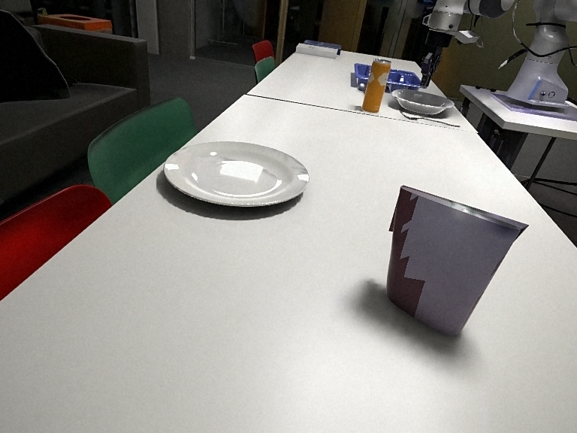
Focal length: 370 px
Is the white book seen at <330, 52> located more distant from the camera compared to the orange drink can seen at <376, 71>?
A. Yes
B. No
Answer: A
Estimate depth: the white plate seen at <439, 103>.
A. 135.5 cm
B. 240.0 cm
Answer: A
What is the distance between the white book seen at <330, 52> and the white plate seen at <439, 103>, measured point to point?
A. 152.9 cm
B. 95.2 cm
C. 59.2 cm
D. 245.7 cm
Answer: B
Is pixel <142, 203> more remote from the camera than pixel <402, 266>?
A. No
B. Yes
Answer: B
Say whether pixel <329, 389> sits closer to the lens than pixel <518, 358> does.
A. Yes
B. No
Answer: A
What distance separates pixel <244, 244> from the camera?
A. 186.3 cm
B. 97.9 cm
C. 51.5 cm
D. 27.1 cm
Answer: C
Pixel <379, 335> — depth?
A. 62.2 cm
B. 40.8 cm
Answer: B
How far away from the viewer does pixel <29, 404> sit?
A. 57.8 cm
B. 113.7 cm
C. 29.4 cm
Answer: C
